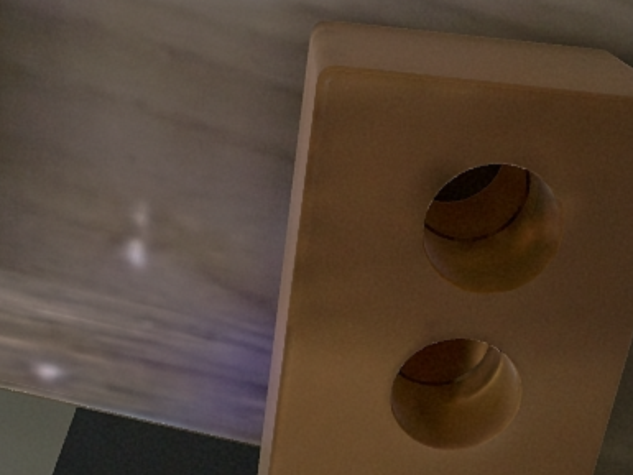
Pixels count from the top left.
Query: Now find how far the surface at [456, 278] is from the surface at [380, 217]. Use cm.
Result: 1.7 cm
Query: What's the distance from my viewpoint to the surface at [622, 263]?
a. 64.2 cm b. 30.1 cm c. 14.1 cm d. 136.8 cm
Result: c
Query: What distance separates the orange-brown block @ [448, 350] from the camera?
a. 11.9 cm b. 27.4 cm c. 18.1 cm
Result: c
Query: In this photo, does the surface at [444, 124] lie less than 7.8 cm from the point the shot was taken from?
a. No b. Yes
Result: a
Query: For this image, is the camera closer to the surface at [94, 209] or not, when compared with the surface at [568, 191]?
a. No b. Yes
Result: a
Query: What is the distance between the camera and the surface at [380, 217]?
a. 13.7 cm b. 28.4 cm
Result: a
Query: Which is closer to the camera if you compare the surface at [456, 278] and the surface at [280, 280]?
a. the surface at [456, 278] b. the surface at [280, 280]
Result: a
